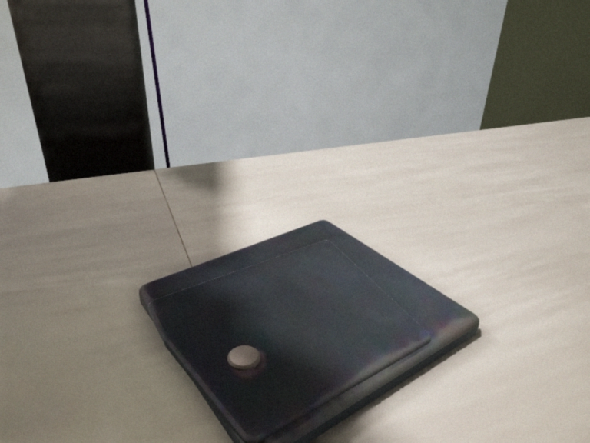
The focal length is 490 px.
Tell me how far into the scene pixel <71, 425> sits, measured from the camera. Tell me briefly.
175 mm from the camera.

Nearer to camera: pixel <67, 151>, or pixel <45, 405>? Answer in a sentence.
Pixel <45, 405> is the nearer one.

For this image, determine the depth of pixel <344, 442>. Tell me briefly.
Close to 172 mm.

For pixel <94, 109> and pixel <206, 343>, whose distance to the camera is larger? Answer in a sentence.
Pixel <94, 109>, it's more distant.

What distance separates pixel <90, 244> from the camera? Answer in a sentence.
Its depth is about 282 mm.

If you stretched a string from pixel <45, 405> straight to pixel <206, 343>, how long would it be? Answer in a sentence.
It comes to 62 mm.

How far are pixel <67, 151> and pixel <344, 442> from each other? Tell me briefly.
Estimated: 505 mm.

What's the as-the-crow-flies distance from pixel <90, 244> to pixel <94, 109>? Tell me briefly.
Around 322 mm, point to point.

